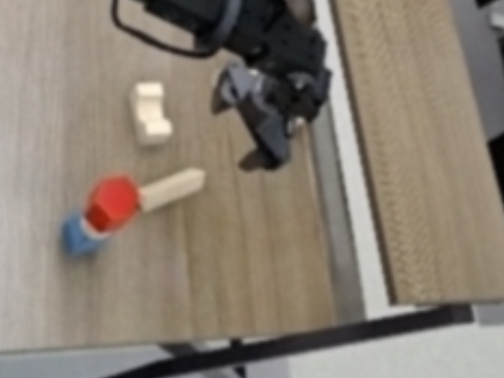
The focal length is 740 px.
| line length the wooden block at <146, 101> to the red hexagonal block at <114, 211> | 21.0 cm |
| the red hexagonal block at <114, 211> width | 5.0 cm |
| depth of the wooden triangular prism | 77.3 cm |
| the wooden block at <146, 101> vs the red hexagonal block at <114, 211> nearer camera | The red hexagonal block |
